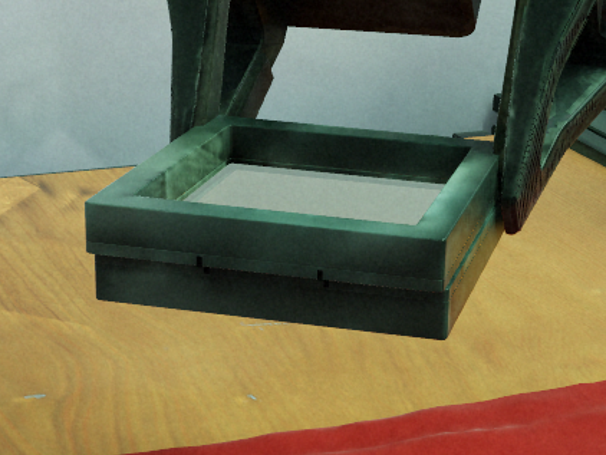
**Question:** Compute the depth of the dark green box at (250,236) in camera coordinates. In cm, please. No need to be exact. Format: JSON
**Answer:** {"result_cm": 28}

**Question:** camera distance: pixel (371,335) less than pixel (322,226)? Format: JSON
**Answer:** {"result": false}

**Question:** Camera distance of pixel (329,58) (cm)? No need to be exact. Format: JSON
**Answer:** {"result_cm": 82}

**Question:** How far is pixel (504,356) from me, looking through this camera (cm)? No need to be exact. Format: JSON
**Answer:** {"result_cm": 53}

